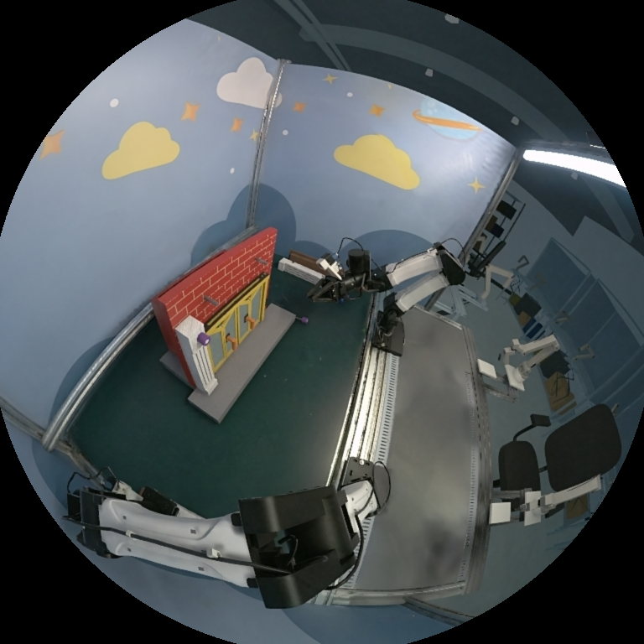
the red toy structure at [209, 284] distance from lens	16.1 inches
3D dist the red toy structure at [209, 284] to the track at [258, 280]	7.9 inches
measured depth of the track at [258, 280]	23.5 inches
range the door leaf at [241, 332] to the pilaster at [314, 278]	17.7 inches
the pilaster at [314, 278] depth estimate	38.4 inches
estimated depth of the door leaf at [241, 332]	25.1 inches
